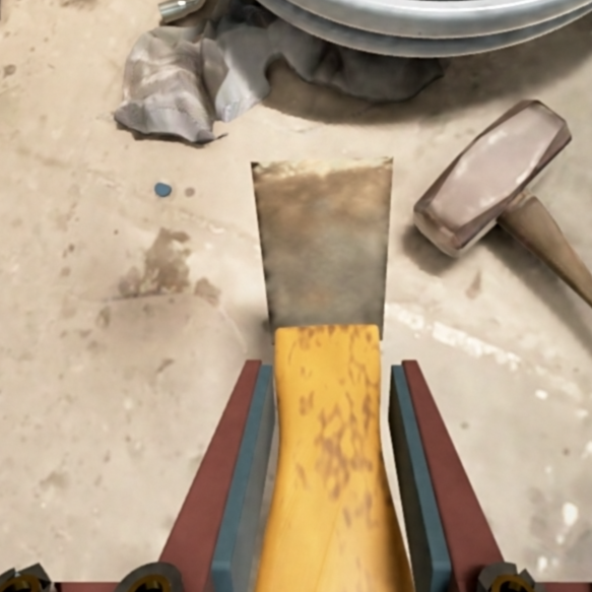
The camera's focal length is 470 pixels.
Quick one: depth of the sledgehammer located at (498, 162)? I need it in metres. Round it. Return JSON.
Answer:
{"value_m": 0.26}
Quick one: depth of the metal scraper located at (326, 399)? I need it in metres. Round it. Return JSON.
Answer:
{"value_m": 0.13}
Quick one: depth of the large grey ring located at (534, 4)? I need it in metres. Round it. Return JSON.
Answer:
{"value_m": 0.24}
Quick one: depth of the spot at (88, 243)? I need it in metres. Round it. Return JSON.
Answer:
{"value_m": 0.37}
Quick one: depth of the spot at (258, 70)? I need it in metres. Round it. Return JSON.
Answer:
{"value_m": 0.34}
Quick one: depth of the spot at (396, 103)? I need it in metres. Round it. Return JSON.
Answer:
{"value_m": 0.33}
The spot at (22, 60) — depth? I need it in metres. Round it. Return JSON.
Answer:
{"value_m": 0.41}
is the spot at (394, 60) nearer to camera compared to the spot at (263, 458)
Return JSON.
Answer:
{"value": false}
